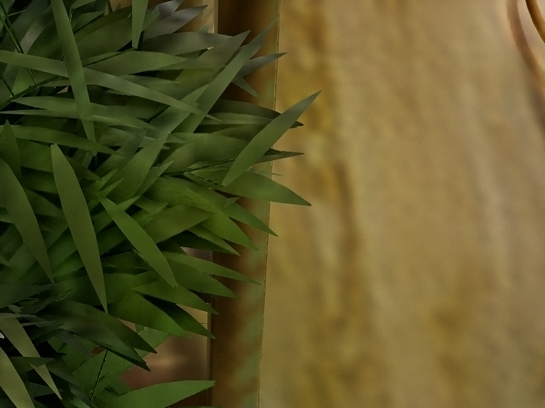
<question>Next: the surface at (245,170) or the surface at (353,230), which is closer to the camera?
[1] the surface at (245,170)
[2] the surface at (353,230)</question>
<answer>1</answer>
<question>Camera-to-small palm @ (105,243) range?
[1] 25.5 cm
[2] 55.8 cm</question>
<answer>2</answer>
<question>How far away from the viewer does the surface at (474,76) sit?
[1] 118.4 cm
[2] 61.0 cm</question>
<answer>1</answer>
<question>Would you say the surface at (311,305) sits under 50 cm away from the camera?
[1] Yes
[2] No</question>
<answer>2</answer>
